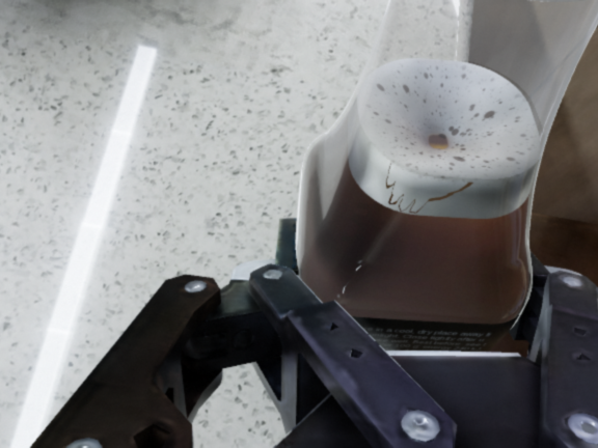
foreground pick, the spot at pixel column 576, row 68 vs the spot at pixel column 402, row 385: The spot at pixel column 402, row 385
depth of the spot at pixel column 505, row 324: 12.4 cm
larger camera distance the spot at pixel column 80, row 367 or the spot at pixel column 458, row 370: The spot at pixel column 80, row 367
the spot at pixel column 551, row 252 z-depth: 117.4 cm
